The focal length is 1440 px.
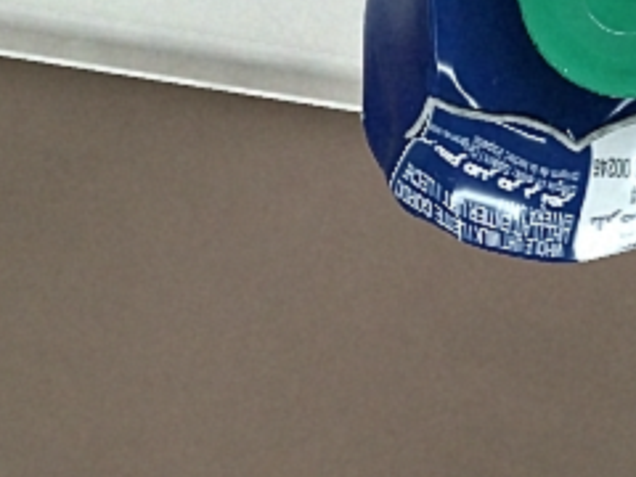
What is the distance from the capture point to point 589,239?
232mm

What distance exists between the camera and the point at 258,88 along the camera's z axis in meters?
0.432

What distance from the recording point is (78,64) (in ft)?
1.417

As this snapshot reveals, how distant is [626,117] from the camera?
8.76 inches

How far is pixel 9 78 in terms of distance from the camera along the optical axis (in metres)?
0.455

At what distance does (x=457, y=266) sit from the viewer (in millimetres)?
475

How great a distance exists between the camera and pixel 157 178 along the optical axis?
18.44 inches

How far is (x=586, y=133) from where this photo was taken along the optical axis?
0.225 metres

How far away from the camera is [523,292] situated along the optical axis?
0.478 meters
